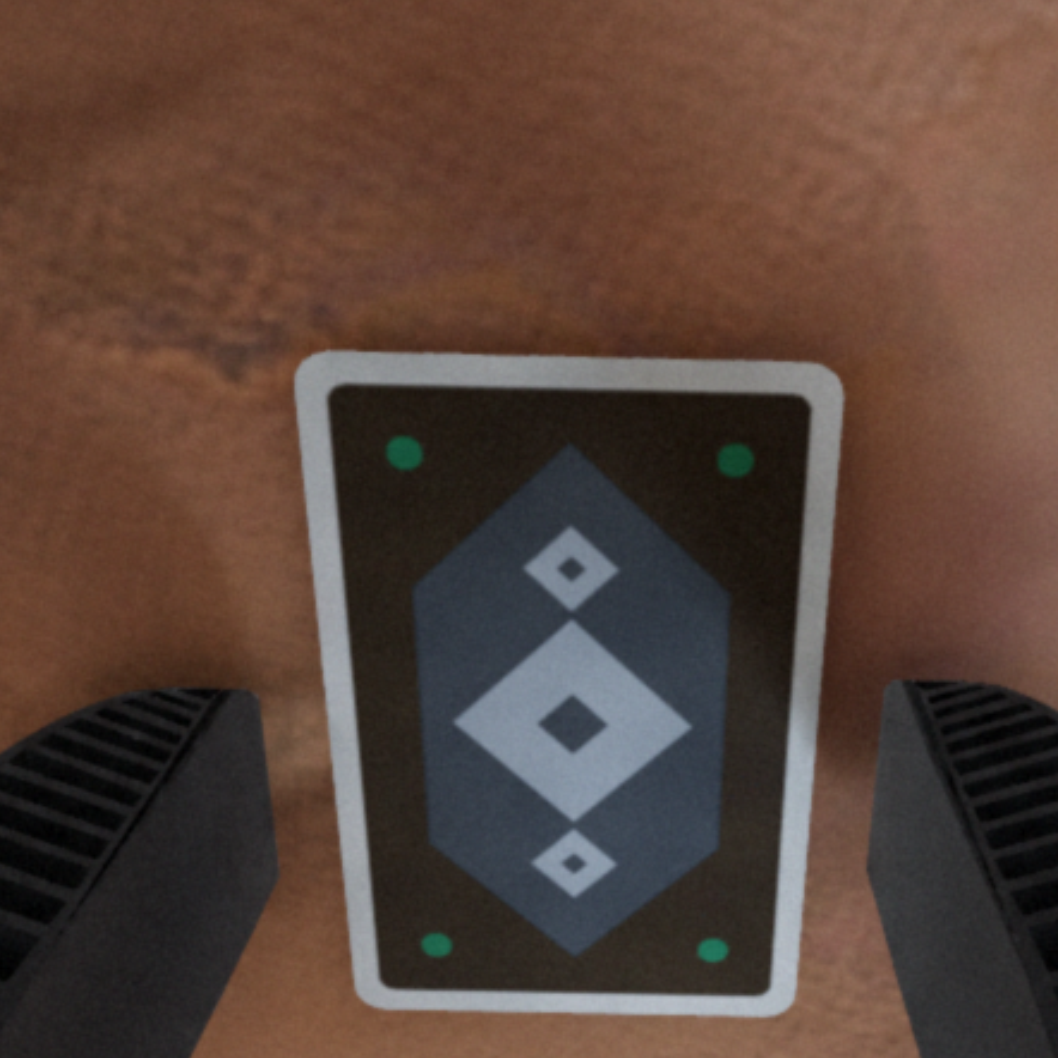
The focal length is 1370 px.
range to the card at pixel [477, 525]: 6 in
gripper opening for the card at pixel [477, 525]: 2 in
